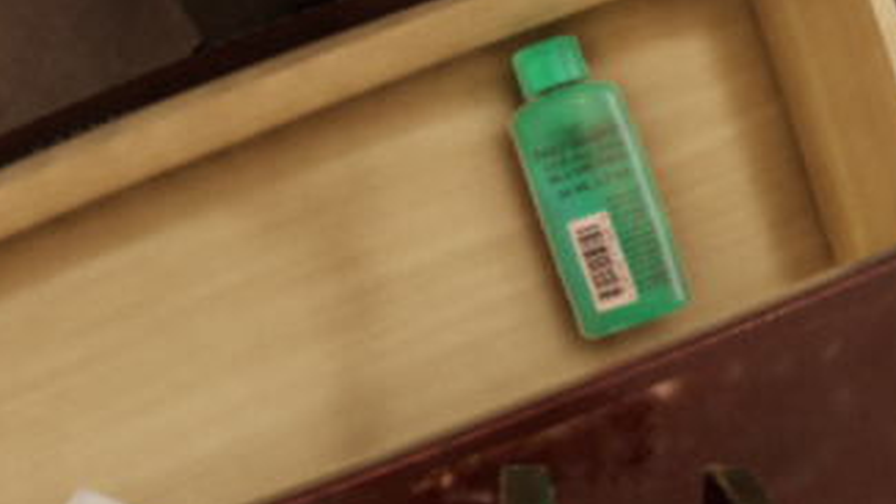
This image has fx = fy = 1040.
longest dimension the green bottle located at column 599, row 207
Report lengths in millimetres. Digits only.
82
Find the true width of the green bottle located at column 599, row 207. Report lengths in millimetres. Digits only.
39
